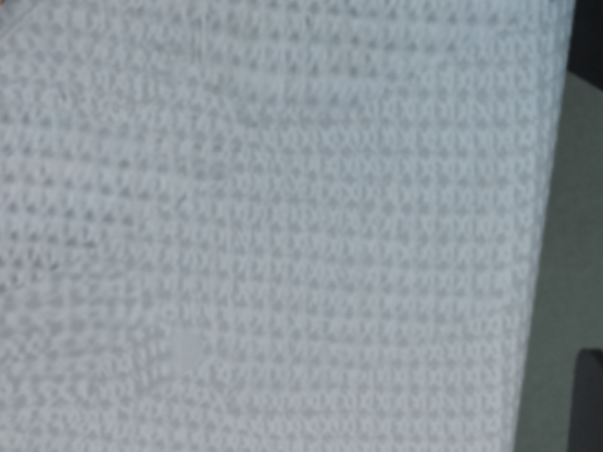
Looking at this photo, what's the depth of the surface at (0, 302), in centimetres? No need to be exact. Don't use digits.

Forty-six centimetres.

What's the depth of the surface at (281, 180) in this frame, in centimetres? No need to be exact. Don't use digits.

Forty-five centimetres.

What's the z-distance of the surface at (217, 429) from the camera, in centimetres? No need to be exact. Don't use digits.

Forty-eight centimetres.

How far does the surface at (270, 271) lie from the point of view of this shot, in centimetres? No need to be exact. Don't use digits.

Forty-six centimetres.

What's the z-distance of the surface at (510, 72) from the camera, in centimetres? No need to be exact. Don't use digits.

Forty-four centimetres.

